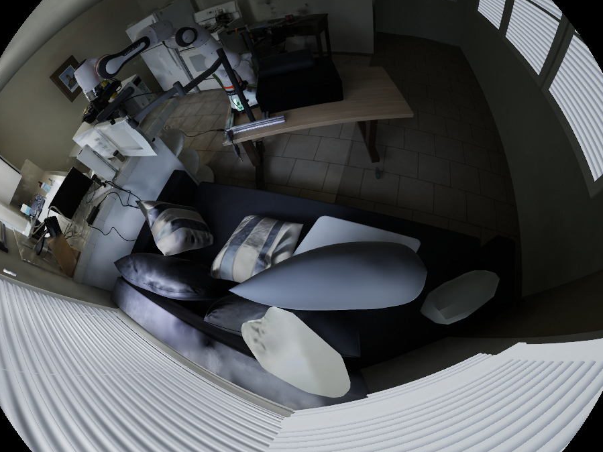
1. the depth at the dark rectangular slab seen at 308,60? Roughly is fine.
121cm
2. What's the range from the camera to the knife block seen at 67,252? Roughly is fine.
85cm
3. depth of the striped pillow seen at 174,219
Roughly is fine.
111cm
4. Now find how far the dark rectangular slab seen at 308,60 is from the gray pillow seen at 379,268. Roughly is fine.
130cm
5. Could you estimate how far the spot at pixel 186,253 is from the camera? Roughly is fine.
138cm
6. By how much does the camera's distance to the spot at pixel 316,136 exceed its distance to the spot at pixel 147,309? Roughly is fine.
124cm
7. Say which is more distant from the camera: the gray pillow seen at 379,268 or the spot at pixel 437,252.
the spot at pixel 437,252
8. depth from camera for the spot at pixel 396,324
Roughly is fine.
102cm
